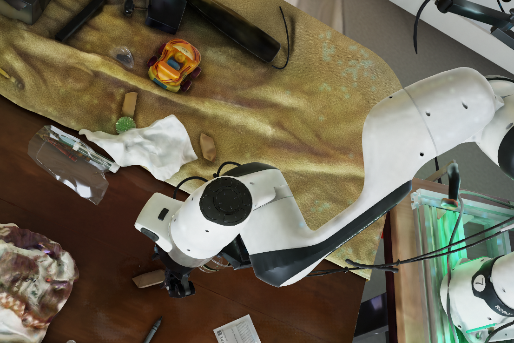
I'm wondering whether the plastic bag seen at (59, 159) is less wide than 0.2m. (Y/N) Answer: Y
What is the longest measurement of the plastic bag seen at (59, 159)? Answer: About 0.16m
Estimate depth: the plastic bag seen at (59, 159). Answer: About 1.18m
What distance is there between the plastic bag seen at (59, 159) and the white tissue seen at (160, 144)? Answer: About 0.19m
The white tissue seen at (160, 144) — depth? Answer: About 1.27m
